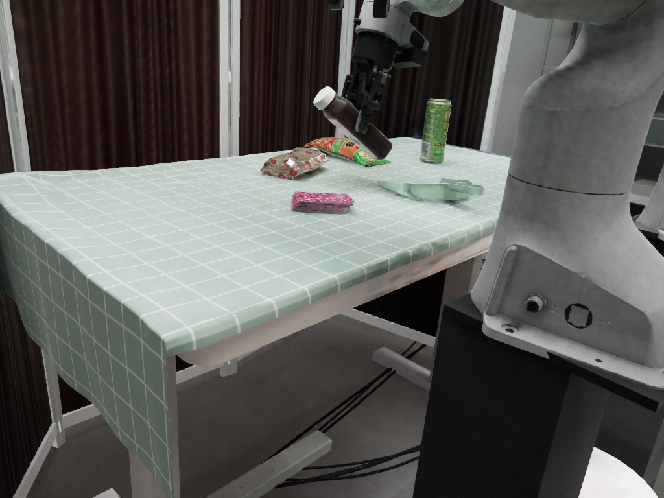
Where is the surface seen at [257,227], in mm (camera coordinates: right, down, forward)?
(-105, -29, 754)

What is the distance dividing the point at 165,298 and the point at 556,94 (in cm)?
40.1

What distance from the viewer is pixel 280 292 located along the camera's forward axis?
56.5 centimetres

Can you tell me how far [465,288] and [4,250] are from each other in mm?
1103

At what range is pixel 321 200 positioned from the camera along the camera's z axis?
846 mm

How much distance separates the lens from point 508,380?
1.735 ft

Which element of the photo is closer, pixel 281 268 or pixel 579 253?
pixel 579 253

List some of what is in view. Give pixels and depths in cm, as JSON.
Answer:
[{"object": "dark brown bottle", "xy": [377, 149], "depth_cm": 98.1}, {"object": "green drink can", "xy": [437, 142], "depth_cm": 126.6}, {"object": "shiny brownish bag", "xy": [307, 156], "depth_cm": 109.7}, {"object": "light green dustpan", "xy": [449, 187], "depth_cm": 93.9}]

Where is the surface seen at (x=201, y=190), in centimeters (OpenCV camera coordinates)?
(-22.2, -10.0, 91.8)

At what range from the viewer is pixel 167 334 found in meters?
0.463

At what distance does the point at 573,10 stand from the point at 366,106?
0.529m

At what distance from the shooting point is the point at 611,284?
17.90 inches

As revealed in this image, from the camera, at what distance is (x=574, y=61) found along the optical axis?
49.3 cm

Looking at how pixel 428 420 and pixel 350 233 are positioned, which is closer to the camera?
pixel 428 420

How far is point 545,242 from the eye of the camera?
48.5 cm

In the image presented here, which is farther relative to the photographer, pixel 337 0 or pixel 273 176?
pixel 273 176

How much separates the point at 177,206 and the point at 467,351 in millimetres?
488

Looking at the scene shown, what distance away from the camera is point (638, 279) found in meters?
0.453
